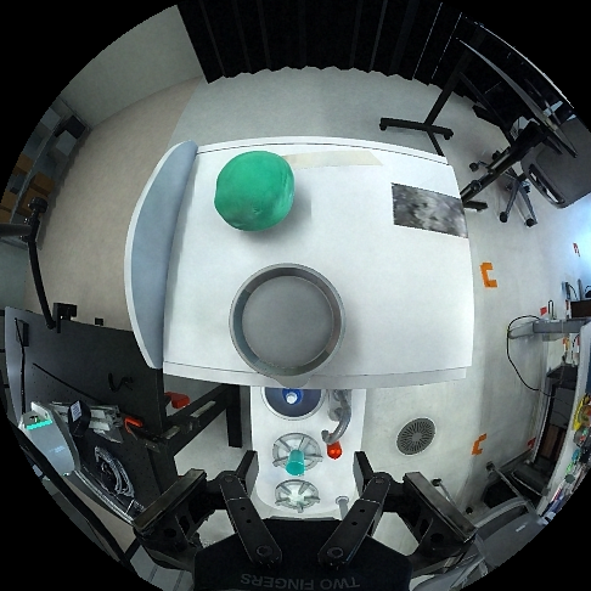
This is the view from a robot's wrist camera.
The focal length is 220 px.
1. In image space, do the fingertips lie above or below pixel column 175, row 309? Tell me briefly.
The fingertips appear below pixel column 175, row 309 in the image.
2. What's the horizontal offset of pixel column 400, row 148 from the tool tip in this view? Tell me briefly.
Just about 10.4 cm right.
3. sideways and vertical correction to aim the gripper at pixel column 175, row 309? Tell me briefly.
Translate 11.9 cm left and 11.4 cm up.
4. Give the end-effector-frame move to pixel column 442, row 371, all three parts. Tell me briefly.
About 12.2 cm right, 5.7 cm up and 2.6 cm forward.
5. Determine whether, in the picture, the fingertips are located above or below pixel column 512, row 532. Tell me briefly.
The fingertips appear above pixel column 512, row 532 in the picture.
